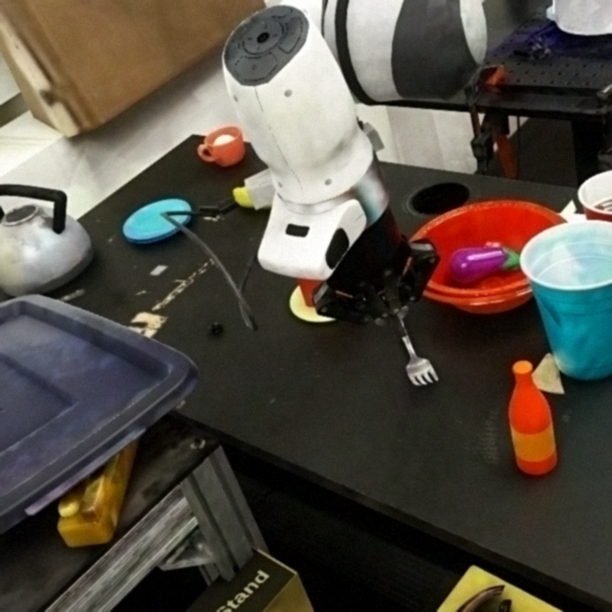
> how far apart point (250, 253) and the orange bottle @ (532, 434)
The distance is about 20.5 inches.
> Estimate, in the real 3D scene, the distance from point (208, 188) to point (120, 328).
It comes to 19.6 inches.
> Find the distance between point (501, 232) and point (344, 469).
Estimated: 13.5 inches.
